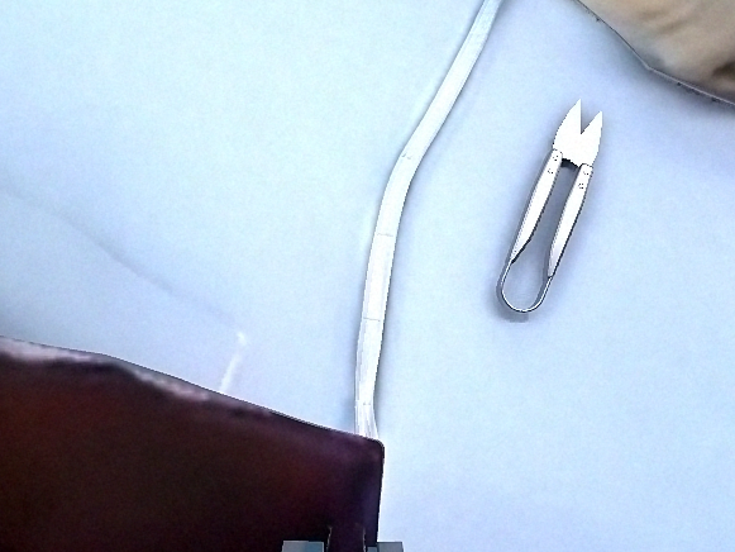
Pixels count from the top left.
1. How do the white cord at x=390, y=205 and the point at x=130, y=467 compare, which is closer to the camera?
point at x=130, y=467
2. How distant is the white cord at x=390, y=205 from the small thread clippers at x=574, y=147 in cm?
9.0
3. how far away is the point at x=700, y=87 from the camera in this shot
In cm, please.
30.5
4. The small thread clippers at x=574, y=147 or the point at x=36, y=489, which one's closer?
point at x=36, y=489
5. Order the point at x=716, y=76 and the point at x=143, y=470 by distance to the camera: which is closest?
point at x=143, y=470
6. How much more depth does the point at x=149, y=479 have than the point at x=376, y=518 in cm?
3.2
